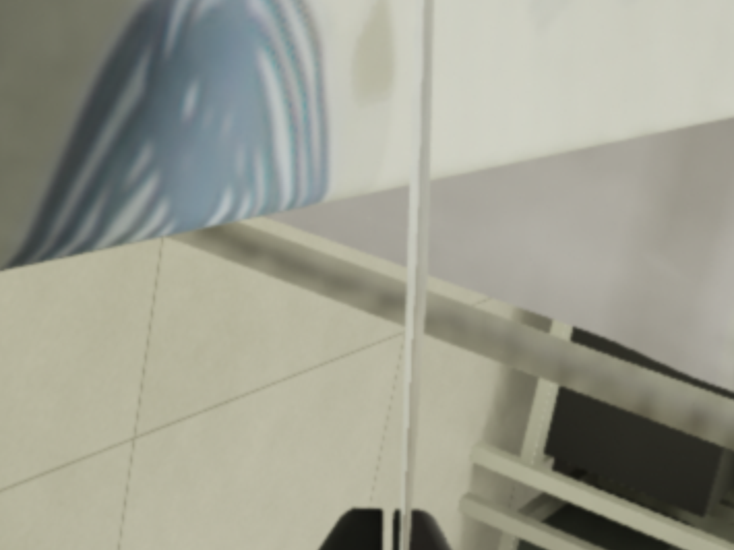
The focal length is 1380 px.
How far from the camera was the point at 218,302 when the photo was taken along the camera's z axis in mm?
1585

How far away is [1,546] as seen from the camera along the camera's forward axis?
138.7cm

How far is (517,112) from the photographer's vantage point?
294mm

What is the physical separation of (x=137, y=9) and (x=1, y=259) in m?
0.037

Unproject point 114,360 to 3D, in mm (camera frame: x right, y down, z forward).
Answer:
(-262, 90, 1453)

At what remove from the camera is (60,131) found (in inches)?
6.95

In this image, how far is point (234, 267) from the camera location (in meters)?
1.592

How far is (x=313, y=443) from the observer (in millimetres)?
1890

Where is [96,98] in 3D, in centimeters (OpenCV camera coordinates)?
(-3.5, -2.3, 18.0)

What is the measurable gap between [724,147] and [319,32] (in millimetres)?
344

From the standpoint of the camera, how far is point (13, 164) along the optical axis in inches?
6.74

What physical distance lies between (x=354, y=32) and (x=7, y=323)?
112.1 cm

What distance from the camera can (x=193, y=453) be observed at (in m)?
1.638

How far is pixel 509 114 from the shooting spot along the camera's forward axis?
29.1 cm

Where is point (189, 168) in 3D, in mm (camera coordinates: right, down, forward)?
(-26, -15, 202)
